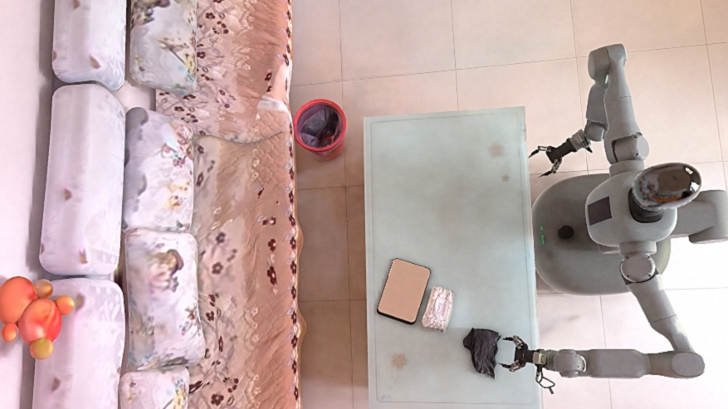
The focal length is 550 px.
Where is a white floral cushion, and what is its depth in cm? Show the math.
Location: (148, 252)
Endpoints: (164, 231), (166, 366)
Size in the image = sqrt((166 - 164)**2 + (366 - 231)**2) = 135 px
True size ~ 59.2 cm
Distance = focal length * true size / size in the image = 550 * 59.2 / 135 = 241.2 cm
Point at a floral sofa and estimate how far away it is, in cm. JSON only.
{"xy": [252, 252], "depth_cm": 254.4}
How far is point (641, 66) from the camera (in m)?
2.748
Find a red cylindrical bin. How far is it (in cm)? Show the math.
Location: (319, 116)
Endpoints: (319, 98), (319, 160)
Size in the image = 160 - 98 = 62 px
True size ~ 33.2 cm
Distance = focal length * true size / size in the image = 550 * 33.2 / 62 = 294.5 cm
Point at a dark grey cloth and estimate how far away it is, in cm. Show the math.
Location: (477, 343)
Endpoints: (477, 372), (483, 328)
Size in the image = sqrt((483 - 477)**2 + (372 - 328)**2) = 44 px
True size ~ 18.1 cm
Distance = focal length * true size / size in the image = 550 * 18.1 / 44 = 226.2 cm
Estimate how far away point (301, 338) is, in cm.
255.7
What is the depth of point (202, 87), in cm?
275.8
